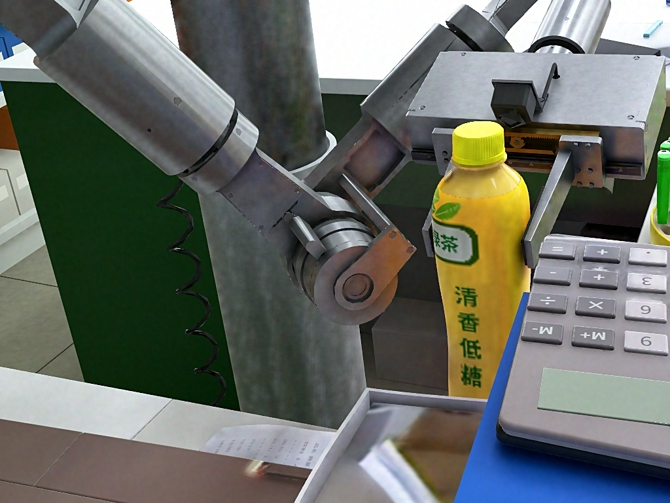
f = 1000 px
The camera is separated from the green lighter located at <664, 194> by 91.8 cm.
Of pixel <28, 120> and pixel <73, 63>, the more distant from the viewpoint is pixel <28, 120>.
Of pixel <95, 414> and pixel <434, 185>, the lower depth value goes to pixel <95, 414>.
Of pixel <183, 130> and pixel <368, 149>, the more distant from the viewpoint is pixel <368, 149>.
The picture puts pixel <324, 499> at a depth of 51.8 cm.
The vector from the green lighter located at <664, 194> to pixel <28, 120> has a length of 128.3 cm.
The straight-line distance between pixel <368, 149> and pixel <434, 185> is 72.3 cm.
